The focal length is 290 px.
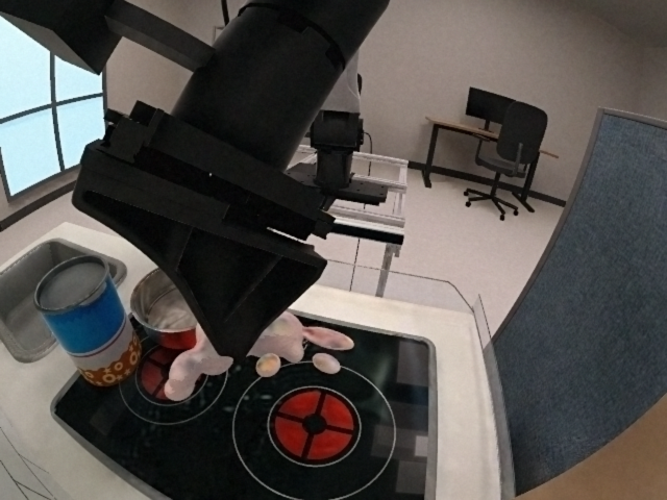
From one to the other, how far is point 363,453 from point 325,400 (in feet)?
0.15

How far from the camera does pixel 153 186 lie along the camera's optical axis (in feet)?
0.23

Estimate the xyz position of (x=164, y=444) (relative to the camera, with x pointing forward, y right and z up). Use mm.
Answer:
(131, -108, -123)

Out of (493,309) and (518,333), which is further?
(493,309)

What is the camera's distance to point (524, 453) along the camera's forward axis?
0.805ft

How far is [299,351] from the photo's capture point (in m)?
0.15

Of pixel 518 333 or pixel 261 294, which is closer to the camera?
pixel 261 294

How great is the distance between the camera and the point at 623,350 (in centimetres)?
16.2

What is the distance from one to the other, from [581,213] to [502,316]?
1181mm

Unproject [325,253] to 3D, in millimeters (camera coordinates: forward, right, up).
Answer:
(1631, -44, -21)

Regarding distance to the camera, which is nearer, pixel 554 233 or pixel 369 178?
pixel 554 233

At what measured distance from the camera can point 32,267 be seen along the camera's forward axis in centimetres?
27.4

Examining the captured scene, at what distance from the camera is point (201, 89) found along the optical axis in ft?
0.27

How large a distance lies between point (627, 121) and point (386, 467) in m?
0.42

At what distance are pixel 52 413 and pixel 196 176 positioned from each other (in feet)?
0.71

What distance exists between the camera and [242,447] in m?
0.14

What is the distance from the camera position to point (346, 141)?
1.385 feet

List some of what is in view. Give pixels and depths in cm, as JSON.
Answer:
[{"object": "blue alphabet soup can", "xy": [109, 357], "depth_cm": 14.9}, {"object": "pink plush toy", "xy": [272, 341], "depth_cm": 14.9}]
